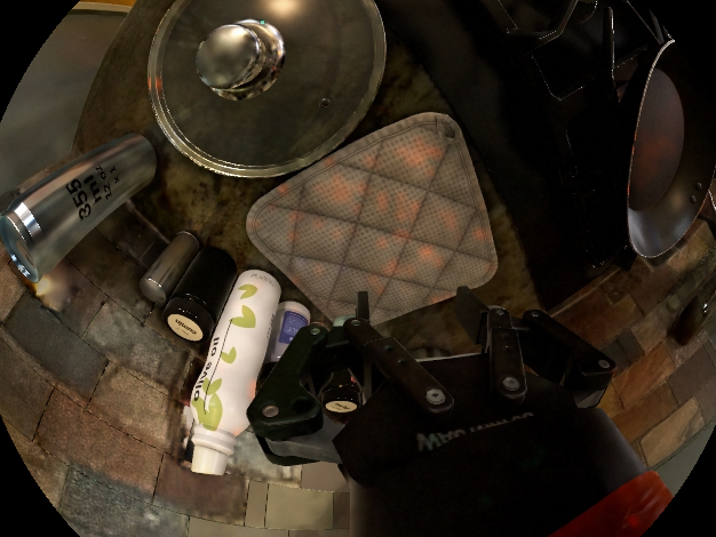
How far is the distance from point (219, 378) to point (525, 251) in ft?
1.067

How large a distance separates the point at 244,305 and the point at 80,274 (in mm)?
167

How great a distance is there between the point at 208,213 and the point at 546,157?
32.5 cm

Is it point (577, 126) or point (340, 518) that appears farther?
point (340, 518)

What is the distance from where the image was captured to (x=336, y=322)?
0.133m

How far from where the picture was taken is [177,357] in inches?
7.88

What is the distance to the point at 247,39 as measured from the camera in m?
0.101

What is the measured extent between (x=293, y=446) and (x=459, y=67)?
242mm

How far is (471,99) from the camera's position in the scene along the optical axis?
16.7cm

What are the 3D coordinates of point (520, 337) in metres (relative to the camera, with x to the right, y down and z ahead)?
(0.081, 0.034, 0.113)

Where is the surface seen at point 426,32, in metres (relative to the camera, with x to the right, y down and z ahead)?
(0.049, -0.171, 0.136)

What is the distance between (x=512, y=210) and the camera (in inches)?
8.94

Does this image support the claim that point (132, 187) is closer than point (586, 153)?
Yes

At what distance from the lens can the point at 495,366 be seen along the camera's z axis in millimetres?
79

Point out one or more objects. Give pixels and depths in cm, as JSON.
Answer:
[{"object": "silver canister", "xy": [125, 174], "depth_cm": 14.6}, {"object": "grate", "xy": [573, 182], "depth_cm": 17.0}, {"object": "quilted pot holder", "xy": [412, 184], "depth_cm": 21.2}, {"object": "small gray shaker", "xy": [152, 285], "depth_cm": 18.5}, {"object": "white bottle", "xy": [224, 375], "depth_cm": 17.3}, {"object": "frying pan", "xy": [653, 210], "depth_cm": 14.8}]

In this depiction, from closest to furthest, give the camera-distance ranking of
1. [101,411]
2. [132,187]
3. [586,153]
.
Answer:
[101,411] → [132,187] → [586,153]

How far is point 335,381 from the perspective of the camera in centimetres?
28.4

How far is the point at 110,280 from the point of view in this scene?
17.2 cm
